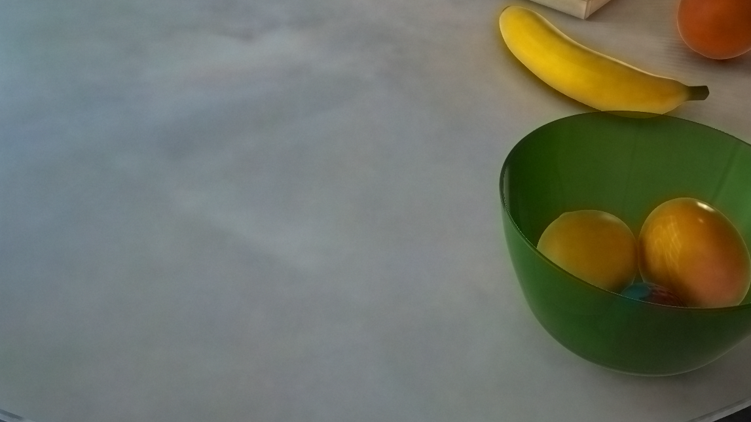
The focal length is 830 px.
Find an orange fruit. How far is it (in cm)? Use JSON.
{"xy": [707, 26], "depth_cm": 65.0}
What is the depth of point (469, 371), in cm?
42.8
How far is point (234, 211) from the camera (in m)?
0.517
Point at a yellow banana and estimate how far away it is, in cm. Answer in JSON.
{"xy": [608, 83], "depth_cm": 59.6}
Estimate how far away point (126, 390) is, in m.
0.410
